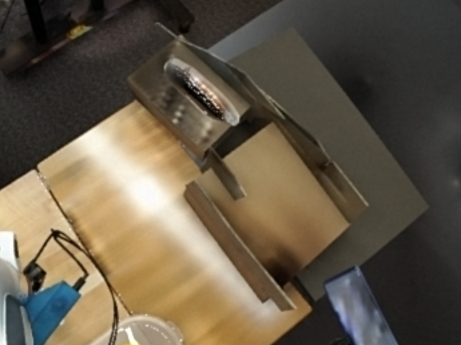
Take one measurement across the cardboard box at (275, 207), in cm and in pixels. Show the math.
Physical span ≈ 30.7 cm
Opposite edges: (209, 149), (323, 249)
Span in the image = √((323 − 209)² + (249 − 149)²) = 152 px
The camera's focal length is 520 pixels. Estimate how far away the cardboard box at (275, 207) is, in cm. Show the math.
Distance from the camera = focal length × physical span ÷ span in the image = 520 × 30.7 ÷ 152 = 105.0 cm
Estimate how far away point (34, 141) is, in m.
1.932
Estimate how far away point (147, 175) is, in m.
1.063
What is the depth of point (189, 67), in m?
1.003
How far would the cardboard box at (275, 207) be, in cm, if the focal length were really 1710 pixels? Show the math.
Distance from the camera = focal length × physical span ÷ span in the image = 1710 × 30.7 ÷ 152 = 345.4 cm
